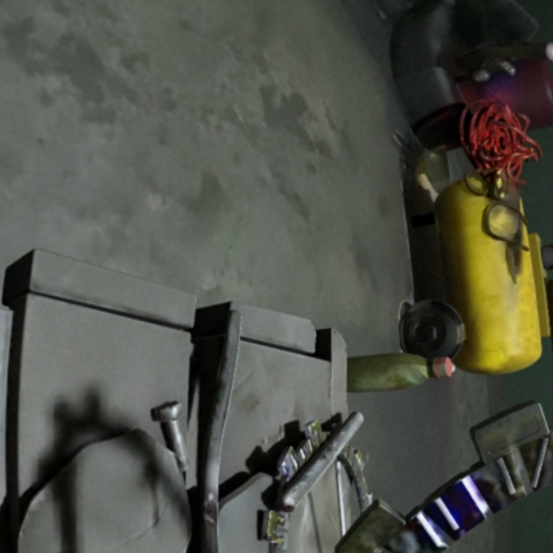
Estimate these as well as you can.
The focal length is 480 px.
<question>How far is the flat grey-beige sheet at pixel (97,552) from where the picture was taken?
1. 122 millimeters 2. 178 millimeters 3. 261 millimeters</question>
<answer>1. 122 millimeters</answer>
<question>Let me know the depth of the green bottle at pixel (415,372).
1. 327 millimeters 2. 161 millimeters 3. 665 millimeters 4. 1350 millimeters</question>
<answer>3. 665 millimeters</answer>
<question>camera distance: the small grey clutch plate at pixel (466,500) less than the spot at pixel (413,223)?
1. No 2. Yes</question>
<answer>2. Yes</answer>
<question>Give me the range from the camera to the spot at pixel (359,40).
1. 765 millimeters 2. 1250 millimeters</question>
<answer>2. 1250 millimeters</answer>
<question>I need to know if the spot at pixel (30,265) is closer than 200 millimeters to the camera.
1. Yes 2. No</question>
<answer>1. Yes</answer>
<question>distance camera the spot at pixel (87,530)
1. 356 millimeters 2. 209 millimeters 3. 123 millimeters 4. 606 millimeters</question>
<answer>3. 123 millimeters</answer>
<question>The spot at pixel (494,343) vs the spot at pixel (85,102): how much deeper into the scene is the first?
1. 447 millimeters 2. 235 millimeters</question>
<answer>1. 447 millimeters</answer>
